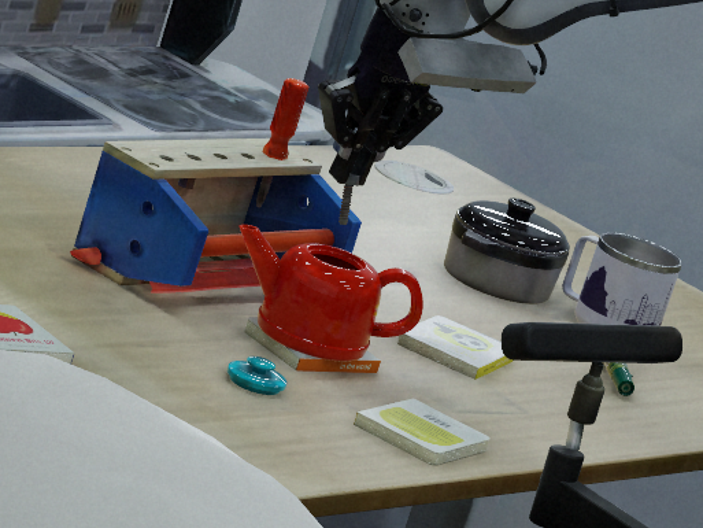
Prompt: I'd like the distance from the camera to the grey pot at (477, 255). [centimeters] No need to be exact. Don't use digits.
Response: three hundred ninety-two centimetres

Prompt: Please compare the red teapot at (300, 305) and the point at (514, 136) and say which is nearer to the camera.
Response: the red teapot at (300, 305)

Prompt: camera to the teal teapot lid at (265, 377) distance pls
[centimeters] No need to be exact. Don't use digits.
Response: three hundred forty-three centimetres

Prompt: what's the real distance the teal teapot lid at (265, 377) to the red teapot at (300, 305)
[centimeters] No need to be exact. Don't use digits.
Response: eleven centimetres

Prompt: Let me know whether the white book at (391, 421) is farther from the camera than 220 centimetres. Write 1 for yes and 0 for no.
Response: 1

